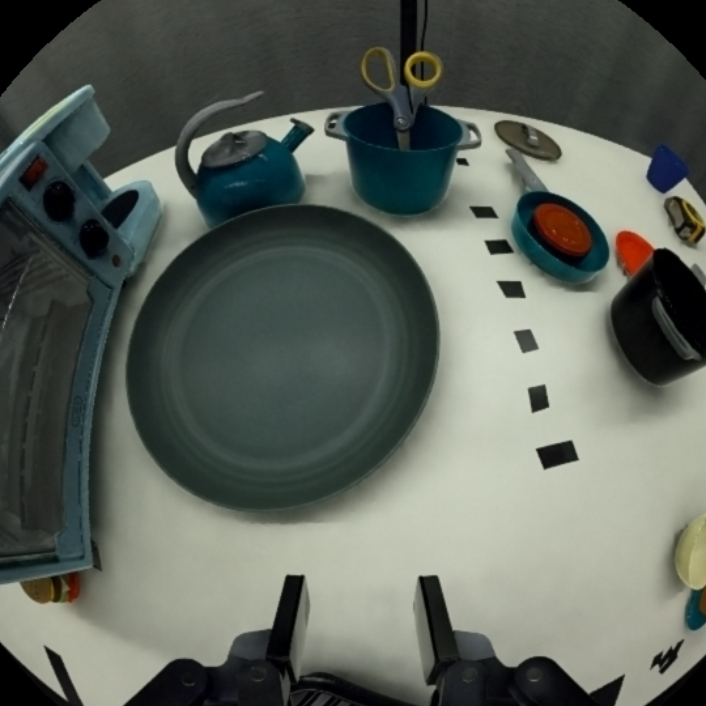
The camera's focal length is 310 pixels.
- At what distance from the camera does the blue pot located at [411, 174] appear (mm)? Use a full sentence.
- The z-distance from the camera to the blue pot located at [411, 174] is 237 millimetres.
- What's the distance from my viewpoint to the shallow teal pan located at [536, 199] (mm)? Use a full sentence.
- The estimated depth of the shallow teal pan located at [536, 199] from the camera is 278 millimetres.
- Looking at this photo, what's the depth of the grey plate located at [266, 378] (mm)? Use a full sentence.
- The distance between the lens and the grey plate located at [266, 378] is 231 millimetres.
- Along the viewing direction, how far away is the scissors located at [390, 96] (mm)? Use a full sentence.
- The scissors located at [390, 96] appears at a camera distance of 242 millimetres.
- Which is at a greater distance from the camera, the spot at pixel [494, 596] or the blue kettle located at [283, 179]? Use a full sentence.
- Comparing the spot at pixel [494, 596] with the blue kettle located at [283, 179], the object at greater depth is the blue kettle located at [283, 179].
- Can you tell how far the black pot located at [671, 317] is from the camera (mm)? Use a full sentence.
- From the lens, the black pot located at [671, 317] is about 146 millimetres away.
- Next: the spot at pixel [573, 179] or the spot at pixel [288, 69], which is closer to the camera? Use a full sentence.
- When the spot at pixel [573, 179] and the spot at pixel [288, 69] are compared by distance to the camera, the closer is the spot at pixel [573, 179].
